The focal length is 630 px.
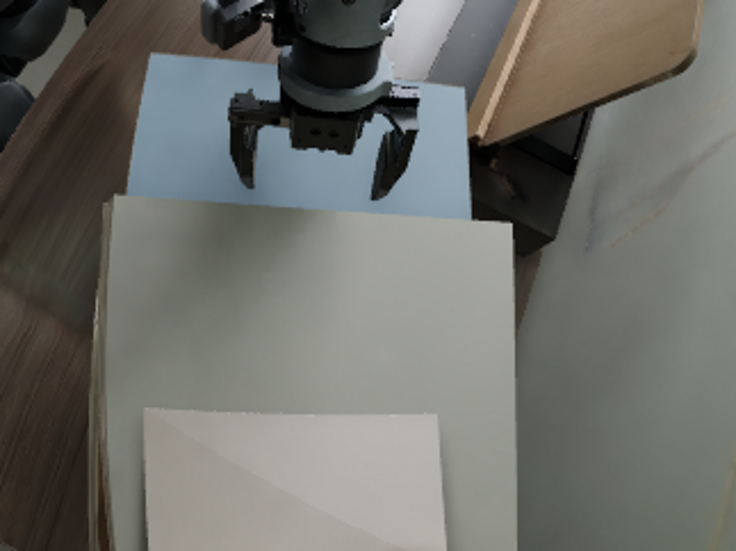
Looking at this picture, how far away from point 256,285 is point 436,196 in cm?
18.0

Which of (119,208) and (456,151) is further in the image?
(456,151)

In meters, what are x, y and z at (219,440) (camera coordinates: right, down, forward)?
(-0.084, 0.092, 0.343)

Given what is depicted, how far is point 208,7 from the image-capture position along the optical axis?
459mm

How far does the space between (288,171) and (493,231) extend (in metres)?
0.16

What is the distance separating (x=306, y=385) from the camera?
0.36 m

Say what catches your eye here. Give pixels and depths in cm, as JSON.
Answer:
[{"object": "wooden book stand", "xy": [584, 48], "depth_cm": 49.4}]

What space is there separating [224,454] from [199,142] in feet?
0.74

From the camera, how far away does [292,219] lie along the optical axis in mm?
366

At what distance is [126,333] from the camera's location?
34.1cm

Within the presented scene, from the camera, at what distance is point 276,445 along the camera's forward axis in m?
0.35

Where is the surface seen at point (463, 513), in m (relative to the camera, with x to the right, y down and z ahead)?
(0.054, 0.147, 0.370)

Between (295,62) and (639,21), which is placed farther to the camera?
(639,21)

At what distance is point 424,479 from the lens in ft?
1.18

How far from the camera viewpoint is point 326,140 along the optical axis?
1.137ft

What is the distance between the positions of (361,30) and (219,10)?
0.741 feet

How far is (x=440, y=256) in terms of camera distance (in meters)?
0.38

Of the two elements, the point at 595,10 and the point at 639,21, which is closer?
the point at 639,21
